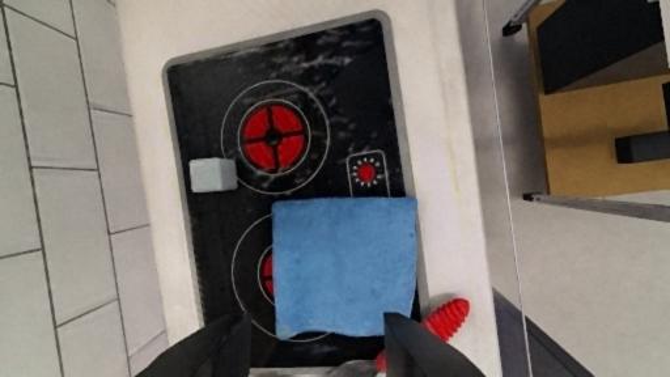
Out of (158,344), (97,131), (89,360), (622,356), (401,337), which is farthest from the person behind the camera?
(622,356)

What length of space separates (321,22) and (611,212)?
553mm

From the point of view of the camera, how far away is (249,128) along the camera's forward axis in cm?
19.8

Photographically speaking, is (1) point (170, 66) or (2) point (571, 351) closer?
(1) point (170, 66)

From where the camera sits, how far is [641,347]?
0.63 meters

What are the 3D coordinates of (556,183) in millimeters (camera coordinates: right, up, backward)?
(521, 11, -567)

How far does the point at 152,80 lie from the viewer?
0.698ft

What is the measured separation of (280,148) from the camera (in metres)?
0.19

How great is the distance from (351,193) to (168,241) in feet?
0.56

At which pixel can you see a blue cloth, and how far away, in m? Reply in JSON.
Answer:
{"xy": [343, 274], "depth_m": 0.184}

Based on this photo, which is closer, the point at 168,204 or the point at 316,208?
the point at 316,208

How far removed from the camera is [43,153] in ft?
0.51

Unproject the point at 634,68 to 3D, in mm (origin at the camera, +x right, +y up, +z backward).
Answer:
(554, 222, -448)

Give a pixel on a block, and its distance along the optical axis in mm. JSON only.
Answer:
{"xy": [219, 174], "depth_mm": 177}

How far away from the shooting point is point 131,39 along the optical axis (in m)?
0.21

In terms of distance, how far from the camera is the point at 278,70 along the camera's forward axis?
19.2 centimetres

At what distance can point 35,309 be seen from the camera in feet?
0.46

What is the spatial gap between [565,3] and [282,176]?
0.67 meters

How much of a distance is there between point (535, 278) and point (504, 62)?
1.949 feet
